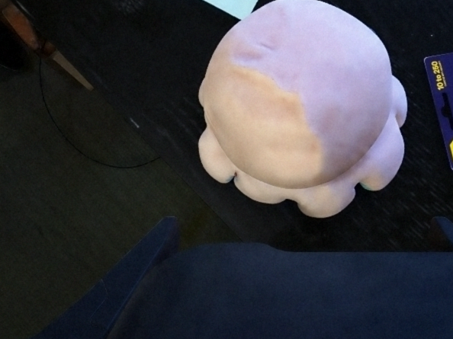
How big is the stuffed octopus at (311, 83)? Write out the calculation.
Actual span ≈ 13.0 cm
Edge pixels: (278, 202), (334, 6)
Apparent span = √((334 - 278)² + (202 - 6)²) = 204 px
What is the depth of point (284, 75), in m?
0.222
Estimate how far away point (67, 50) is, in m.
0.351
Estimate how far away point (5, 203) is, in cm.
104.4
